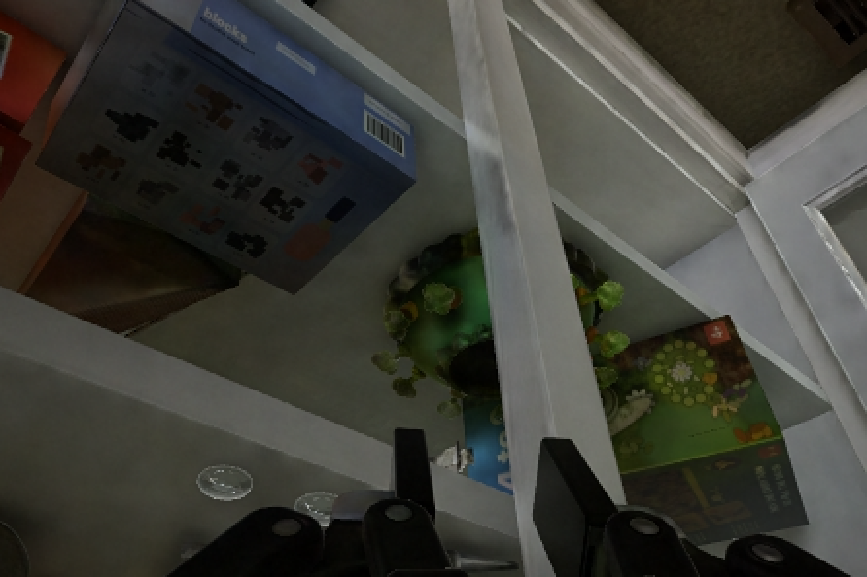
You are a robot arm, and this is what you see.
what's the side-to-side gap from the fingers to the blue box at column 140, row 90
left by 15.5 centimetres
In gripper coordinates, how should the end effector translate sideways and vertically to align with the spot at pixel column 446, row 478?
right by 0.4 centimetres, down by 5.9 centimetres
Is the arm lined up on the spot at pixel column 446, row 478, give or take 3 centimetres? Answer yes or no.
no
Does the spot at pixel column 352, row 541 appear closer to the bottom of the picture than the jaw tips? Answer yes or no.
yes
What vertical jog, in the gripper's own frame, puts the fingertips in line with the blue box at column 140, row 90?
up by 10.4 centimetres
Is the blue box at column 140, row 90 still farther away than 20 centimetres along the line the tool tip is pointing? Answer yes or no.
yes
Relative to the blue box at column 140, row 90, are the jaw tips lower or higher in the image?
lower
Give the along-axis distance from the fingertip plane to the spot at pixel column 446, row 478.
about 11.1 centimetres
